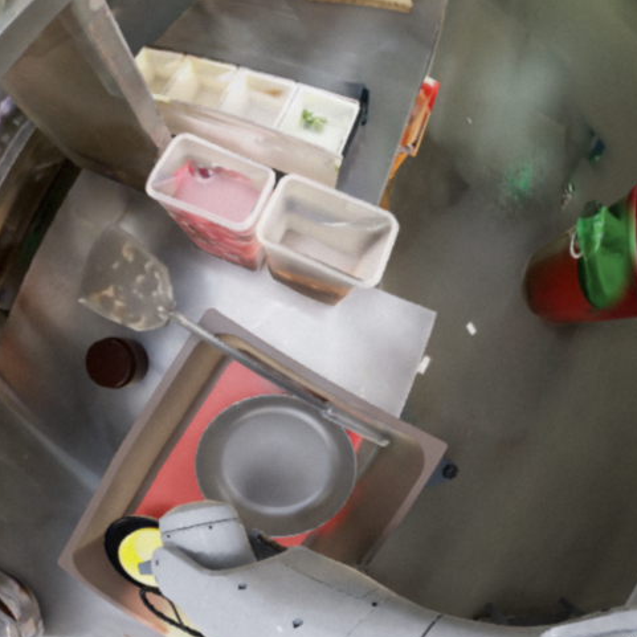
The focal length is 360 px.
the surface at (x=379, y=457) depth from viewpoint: 58 centimetres
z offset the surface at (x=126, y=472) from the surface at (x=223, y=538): 19 centimetres
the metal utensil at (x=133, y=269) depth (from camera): 38 centimetres
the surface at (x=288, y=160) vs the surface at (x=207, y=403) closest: the surface at (x=288, y=160)
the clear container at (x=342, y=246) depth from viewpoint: 55 centimetres
